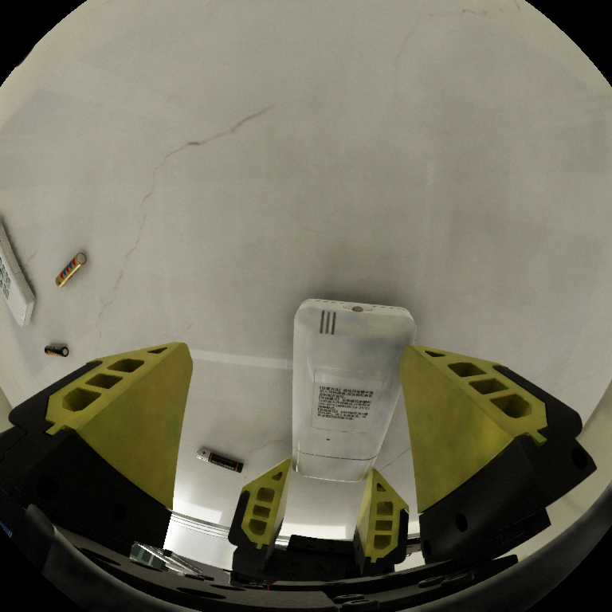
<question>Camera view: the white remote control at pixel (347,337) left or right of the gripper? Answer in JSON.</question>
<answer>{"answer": "right"}</answer>
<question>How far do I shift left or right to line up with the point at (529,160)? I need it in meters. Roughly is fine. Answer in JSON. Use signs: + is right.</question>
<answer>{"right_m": 0.14}</answer>
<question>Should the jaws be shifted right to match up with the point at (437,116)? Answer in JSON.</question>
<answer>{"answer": true}</answer>
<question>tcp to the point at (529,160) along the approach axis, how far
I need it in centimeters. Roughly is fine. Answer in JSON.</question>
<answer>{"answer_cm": 5}</answer>
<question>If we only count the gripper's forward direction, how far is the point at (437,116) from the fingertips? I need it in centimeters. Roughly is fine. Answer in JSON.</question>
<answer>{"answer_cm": 6}</answer>
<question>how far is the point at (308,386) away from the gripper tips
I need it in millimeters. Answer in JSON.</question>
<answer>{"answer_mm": 29}</answer>
